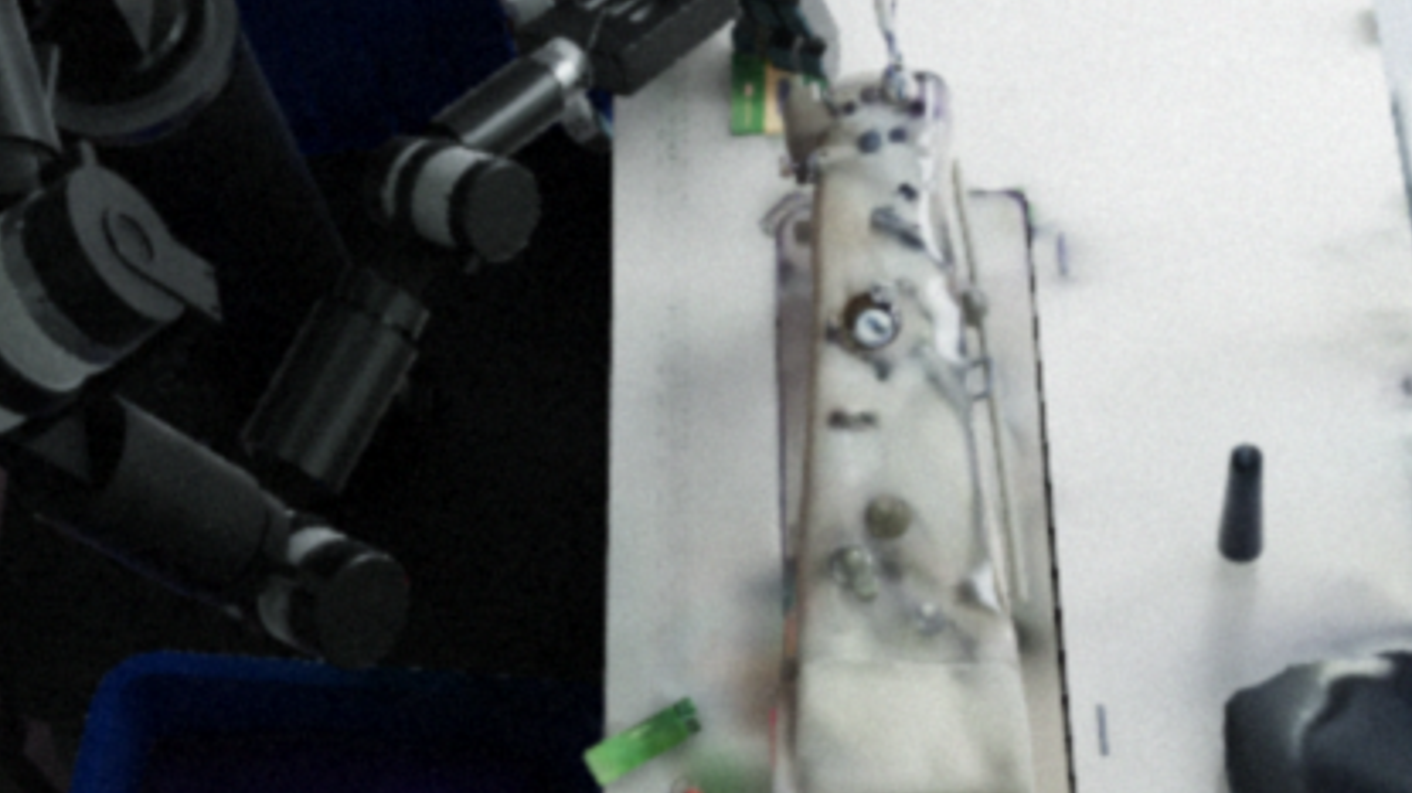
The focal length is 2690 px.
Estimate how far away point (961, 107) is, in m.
1.998
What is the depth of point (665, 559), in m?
1.856
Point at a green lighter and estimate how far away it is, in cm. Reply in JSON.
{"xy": [631, 757], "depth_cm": 177.4}
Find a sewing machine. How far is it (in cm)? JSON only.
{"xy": [903, 556], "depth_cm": 157.7}
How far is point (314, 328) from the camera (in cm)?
171.6
